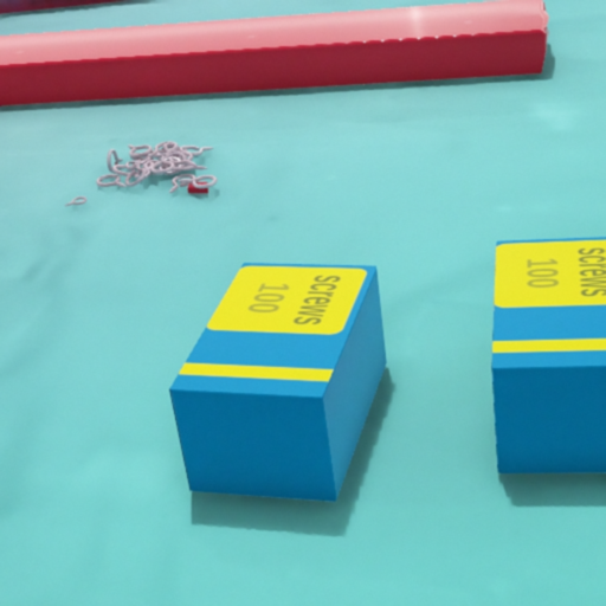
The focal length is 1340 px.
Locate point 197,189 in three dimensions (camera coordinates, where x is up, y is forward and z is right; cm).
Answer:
(3.9, 46.7, -3.7)

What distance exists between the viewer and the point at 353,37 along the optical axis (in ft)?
1.750

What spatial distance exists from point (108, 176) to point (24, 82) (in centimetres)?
9.5

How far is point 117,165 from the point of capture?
0.489 meters

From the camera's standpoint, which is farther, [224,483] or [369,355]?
[369,355]

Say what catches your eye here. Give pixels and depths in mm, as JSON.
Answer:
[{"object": "red strip", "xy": [334, 50], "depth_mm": 531}, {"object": "blue yellow box", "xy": [307, 324], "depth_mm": 325}]

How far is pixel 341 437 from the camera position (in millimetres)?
316

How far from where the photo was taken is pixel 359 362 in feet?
1.085

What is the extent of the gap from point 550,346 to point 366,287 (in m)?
0.054

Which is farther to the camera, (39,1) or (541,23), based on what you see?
(39,1)

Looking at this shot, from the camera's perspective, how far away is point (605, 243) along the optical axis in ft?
1.123

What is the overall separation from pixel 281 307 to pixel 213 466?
0.145ft

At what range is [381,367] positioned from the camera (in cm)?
35.5

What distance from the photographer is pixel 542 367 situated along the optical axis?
298 millimetres

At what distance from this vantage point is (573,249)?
342mm

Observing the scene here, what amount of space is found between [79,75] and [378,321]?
0.251 meters

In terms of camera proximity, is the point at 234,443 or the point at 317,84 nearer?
the point at 234,443

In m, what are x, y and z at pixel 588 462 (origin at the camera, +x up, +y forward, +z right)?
(-0.037, 0.310, 0.066)
